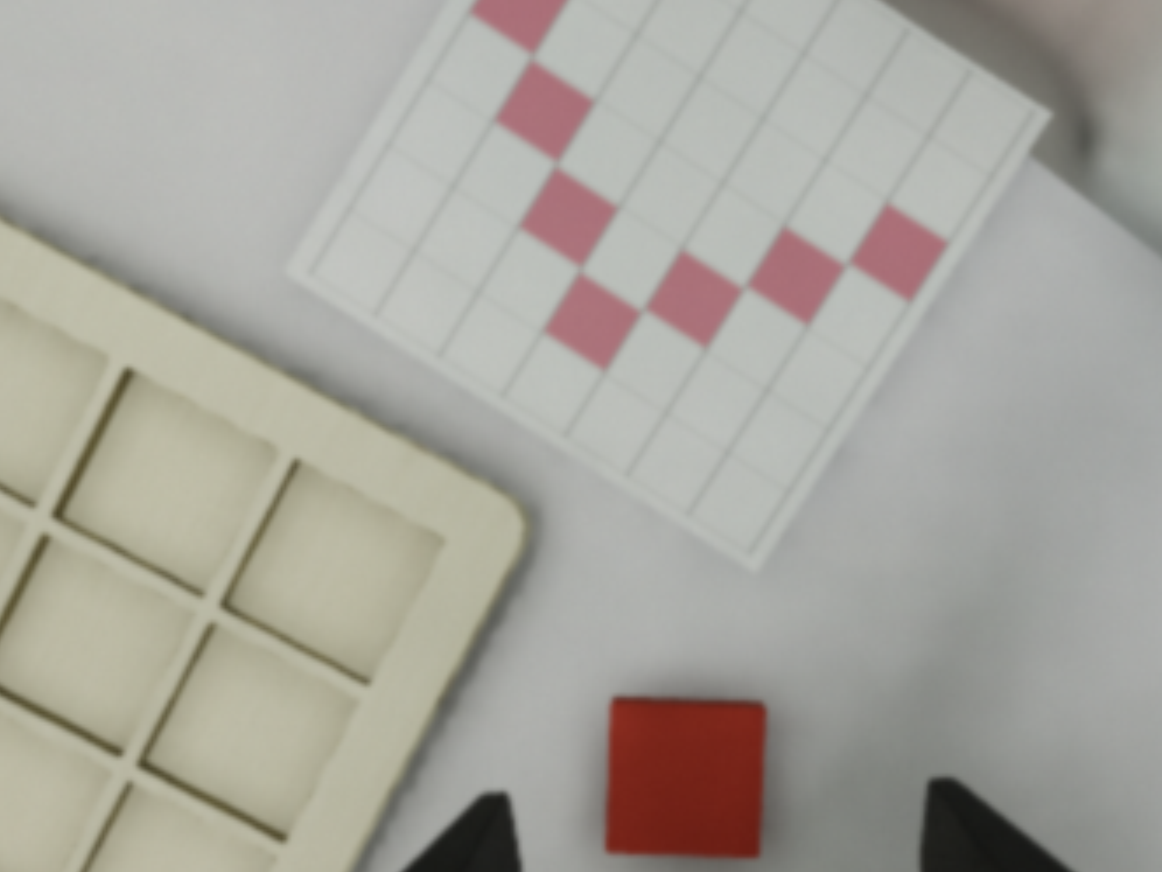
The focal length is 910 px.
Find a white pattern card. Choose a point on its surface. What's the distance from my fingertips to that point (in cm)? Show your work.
Where the fingertips would meet: at (719, 827), depth: about 10.7 cm
White pattern card: at (768, 208), depth: about 14.6 cm
Forward = object depth - fingertip depth = 14.6 - 10.7 = 3.9 cm
Right of the fingertips: about 0.9 cm
Down from the fingertips: about -8.8 cm
Straight-line distance = sqrt(forward^2 + right^2 + down^2) = sqrt(3.9^2 + 0.9^2 + (-8.8)^2) = 9.7 cm
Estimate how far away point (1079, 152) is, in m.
0.159
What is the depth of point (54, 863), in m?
0.150
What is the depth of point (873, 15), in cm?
14.4
